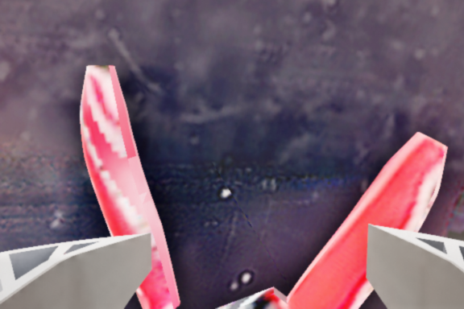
[request] Shift needed to aim at point (141,199), excluding any forward motion?
[reply] left: 3.5 cm; up: 1.2 cm
[request] Shift needed to aim at point (341,298), excluding any forward motion?
[reply] right: 2.6 cm; down: 1.9 cm
[request] Shift needed to aim at point (124,174), excluding any forward motion?
[reply] left: 4.0 cm; up: 2.0 cm
[request] how far do the fingers have to go forward to get to point (124,174)
[reply] 1.0 cm
[request] What is the remaining forward travel for the fingers to reach point (341,298)?
[reply] 1.0 cm
